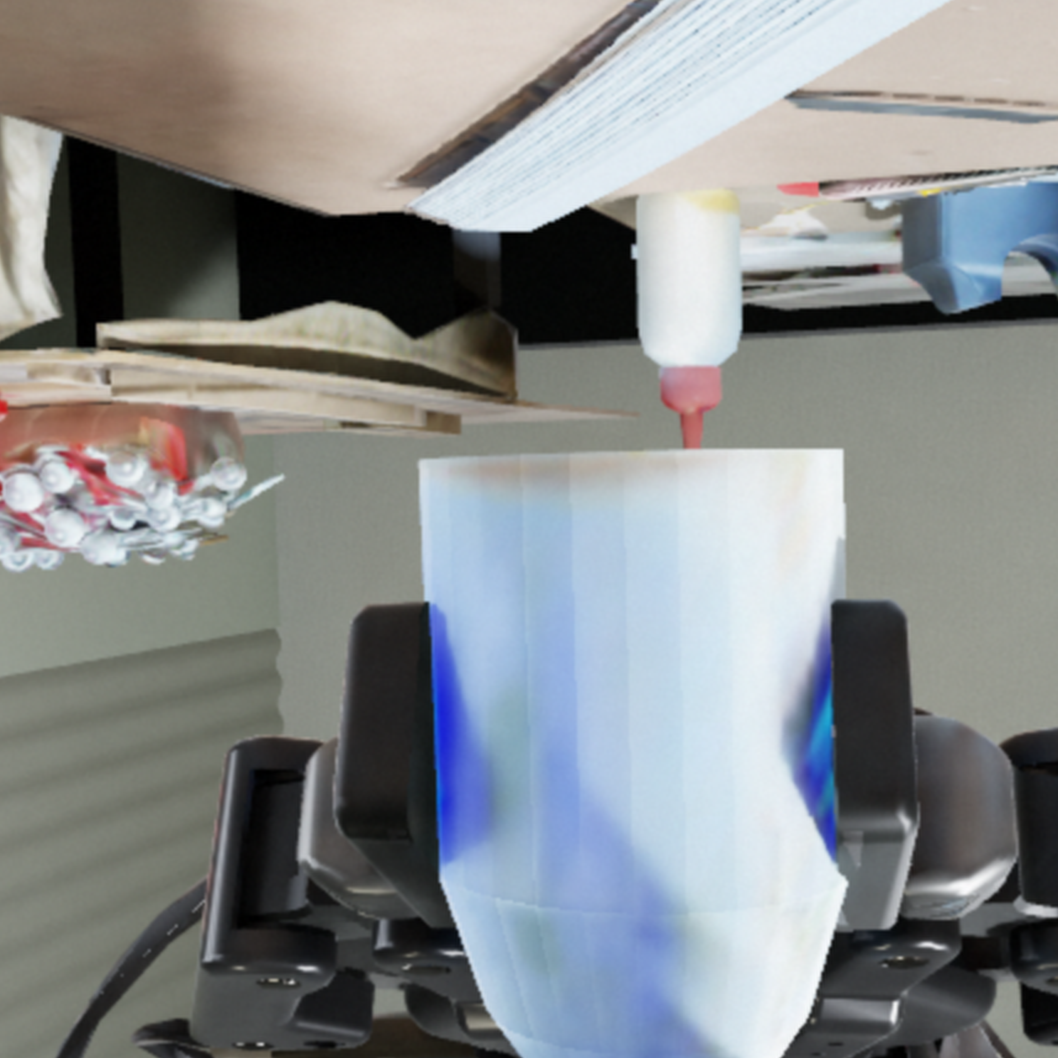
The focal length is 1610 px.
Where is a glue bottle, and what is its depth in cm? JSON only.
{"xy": [711, 304], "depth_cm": 79.1}
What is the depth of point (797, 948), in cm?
13.9
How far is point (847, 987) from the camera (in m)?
0.183
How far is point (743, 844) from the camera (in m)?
0.134
